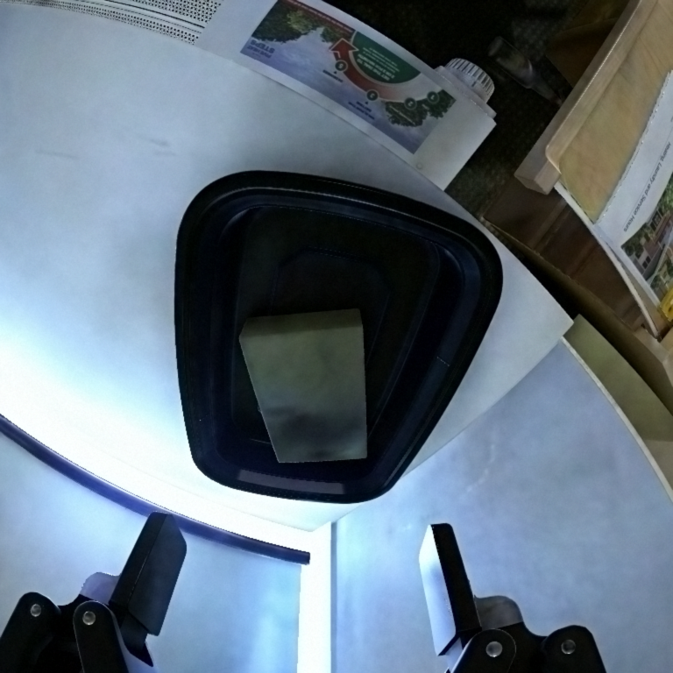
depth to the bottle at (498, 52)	57.0 centimetres
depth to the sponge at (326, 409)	20.2 centimetres
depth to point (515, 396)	22.6 centimetres
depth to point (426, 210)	11.9 centimetres
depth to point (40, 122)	11.3 centimetres
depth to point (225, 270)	16.1 centimetres
